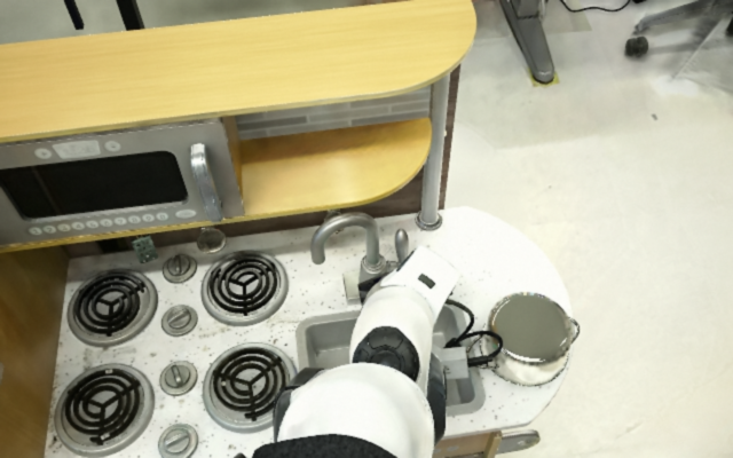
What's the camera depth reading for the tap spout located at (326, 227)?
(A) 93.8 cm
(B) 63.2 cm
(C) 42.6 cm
A
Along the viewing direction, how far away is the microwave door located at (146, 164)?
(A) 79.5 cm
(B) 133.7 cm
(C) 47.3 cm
A
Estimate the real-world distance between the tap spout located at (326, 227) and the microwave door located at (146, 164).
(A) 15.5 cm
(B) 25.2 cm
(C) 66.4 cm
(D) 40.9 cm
B
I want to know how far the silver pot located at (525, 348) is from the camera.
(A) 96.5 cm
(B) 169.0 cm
A
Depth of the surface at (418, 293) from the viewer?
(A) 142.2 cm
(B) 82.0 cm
B
